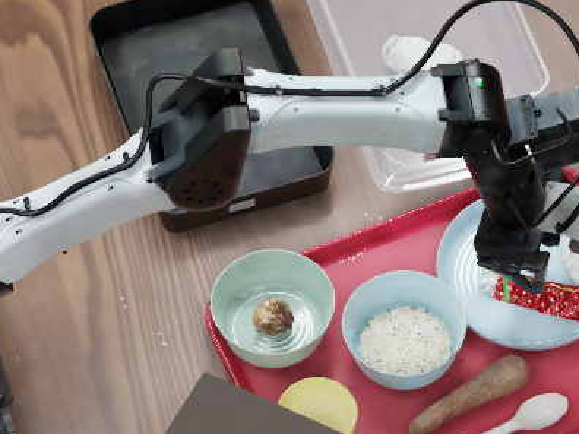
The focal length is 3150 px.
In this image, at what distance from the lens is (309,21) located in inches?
128.70

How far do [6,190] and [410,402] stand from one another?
475mm

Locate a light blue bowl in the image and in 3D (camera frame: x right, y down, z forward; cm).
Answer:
(395, 284), at (10.2, 6.5, 303.4)

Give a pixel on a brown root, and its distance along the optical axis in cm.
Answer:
(449, 406), 297.1 cm

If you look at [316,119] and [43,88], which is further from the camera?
[43,88]

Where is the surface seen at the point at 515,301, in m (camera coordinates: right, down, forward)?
(0.219, 0.082, 3.051)

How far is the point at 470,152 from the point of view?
111.35 inches

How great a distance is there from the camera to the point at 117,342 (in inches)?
120.27

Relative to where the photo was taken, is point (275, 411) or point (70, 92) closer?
point (275, 411)

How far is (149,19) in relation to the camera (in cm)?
325.8

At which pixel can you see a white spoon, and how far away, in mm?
[537, 408], 2986 mm

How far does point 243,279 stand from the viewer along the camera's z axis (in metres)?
3.06

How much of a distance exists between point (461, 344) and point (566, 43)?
16.52 inches

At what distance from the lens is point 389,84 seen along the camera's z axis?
2813 millimetres

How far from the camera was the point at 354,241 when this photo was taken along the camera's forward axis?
3.09 metres

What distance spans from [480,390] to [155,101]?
486 mm

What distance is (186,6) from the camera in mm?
3262

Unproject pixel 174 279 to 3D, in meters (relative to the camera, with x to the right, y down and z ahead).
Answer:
(-0.113, 0.062, 3.094)

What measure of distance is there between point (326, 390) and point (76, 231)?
0.910 feet

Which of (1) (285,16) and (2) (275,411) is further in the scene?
(1) (285,16)
